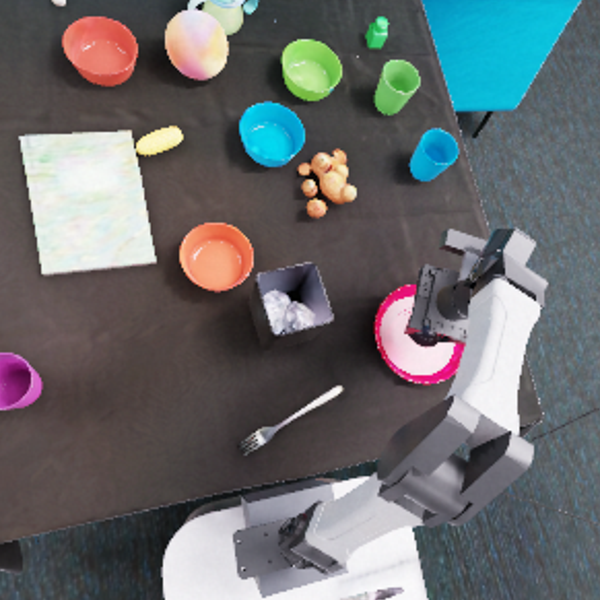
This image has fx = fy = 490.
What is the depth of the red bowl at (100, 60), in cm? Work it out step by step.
Physical span ≈ 12.6 cm
Opposite edges: (75, 22), (128, 76)
Apparent span = sqrt((128 - 75)^2 + (76 - 22)^2) = 76 px
Depth = focal length * physical span / apparent span = 490 * 12.6 / 76 = 81.2 cm
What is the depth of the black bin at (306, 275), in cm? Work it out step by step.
Physical span ≈ 12.3 cm
Opposite edges: (278, 268), (300, 341)
Apparent span = sqrt((300 - 278)^2 + (341 - 268)^2) = 76 px
Depth = focal length * physical span / apparent span = 490 * 12.3 / 76 = 79.3 cm
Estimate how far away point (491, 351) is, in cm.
49.0
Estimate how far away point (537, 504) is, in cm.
150.3
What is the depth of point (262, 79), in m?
0.961
